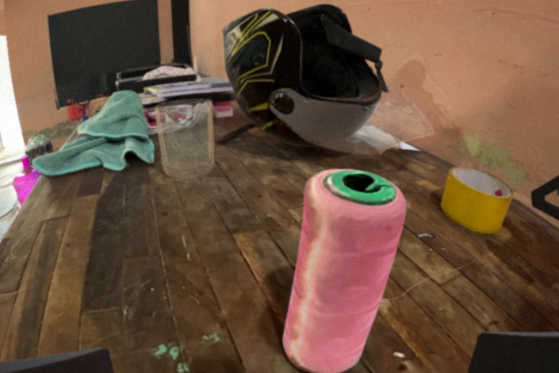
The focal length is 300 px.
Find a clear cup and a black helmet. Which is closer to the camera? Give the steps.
Clear cup: at (181, 121), depth: about 36.3 cm
Black helmet: at (327, 94), depth: about 53.3 cm
Comparison: 36.3 < 53.3
Closer: clear cup
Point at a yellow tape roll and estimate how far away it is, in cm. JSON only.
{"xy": [487, 200], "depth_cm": 26.6}
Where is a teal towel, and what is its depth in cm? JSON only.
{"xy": [104, 136], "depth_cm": 49.1}
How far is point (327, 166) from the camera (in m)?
0.445
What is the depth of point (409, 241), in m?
0.278
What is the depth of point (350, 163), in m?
0.459
